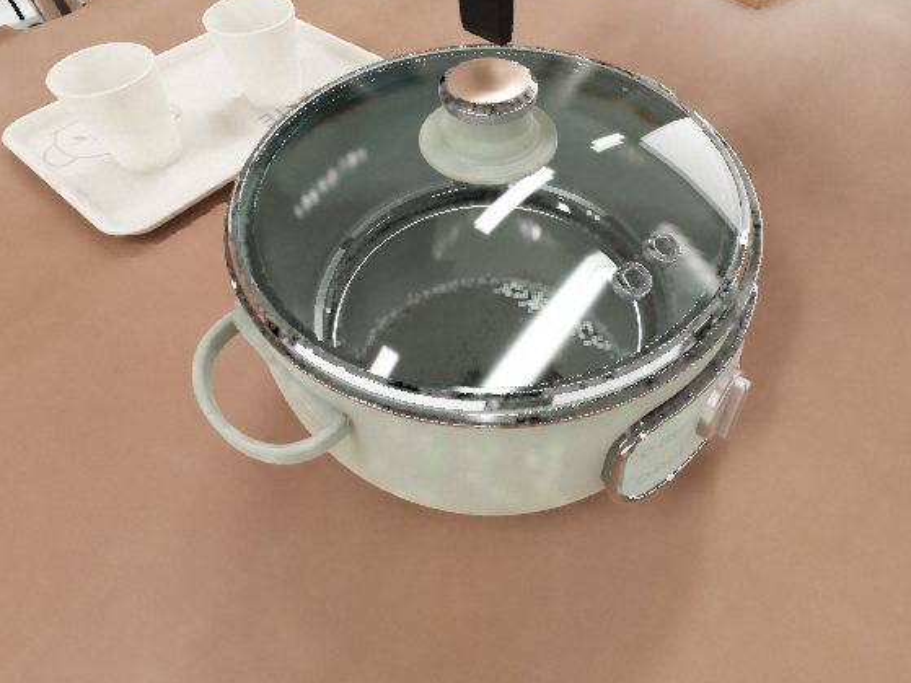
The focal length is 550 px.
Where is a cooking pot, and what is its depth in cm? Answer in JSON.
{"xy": [450, 470], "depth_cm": 21.5}
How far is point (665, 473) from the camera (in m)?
0.246
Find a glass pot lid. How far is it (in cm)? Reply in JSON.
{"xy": [592, 258], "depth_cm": 21.1}
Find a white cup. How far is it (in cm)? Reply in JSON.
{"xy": [271, 54], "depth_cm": 49.0}
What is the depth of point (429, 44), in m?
0.621
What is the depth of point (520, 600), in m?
0.277
